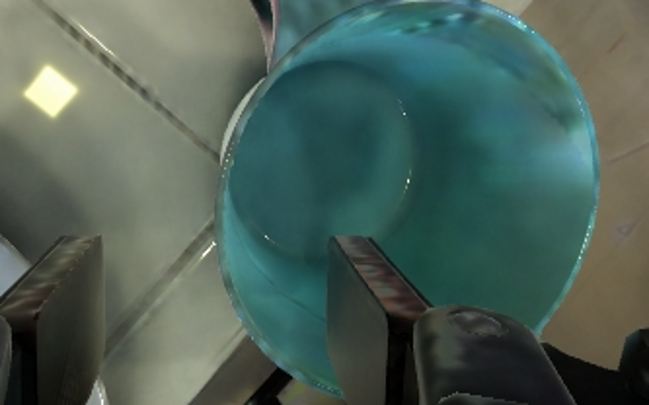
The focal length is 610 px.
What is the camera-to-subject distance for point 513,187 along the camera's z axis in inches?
7.14

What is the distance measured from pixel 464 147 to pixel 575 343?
1.511m

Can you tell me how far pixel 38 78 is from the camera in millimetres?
165

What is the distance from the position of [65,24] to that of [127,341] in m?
0.102

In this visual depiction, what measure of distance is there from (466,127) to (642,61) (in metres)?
1.439

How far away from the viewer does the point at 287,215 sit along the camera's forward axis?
0.199 meters

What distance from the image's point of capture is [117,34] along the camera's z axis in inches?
6.71

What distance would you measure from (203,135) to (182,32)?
0.033 m

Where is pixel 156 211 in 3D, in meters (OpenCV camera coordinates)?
(-0.053, 0.003, 0.188)

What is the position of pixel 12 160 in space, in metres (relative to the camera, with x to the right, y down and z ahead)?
(-0.092, -0.012, 0.168)

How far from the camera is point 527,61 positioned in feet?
0.510

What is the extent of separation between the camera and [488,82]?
170mm

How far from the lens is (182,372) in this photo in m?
0.203

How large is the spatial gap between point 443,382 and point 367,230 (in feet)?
0.516

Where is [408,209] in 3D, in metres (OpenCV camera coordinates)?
(0.027, 0.002, 0.212)

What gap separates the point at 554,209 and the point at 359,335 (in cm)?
10.3

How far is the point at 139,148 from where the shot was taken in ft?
0.594

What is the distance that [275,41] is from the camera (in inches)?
4.95
